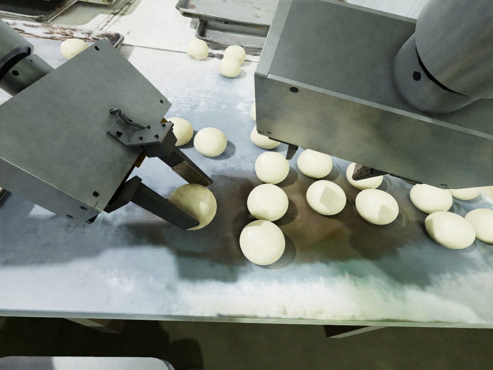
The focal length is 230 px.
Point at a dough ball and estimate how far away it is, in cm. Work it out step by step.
Pixel: (266, 204)
Edges: (247, 199), (288, 205)
Size in pixels = √((288 − 247)² + (205 − 199)²) = 41 px
Actual size ≈ 5.9 cm
Distance from the camera = focal length × actual size ÷ size in pixels = 230 × 5.9 ÷ 41 = 33.1 cm
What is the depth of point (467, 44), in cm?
6.4
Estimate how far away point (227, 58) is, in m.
0.578
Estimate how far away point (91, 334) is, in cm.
88.7
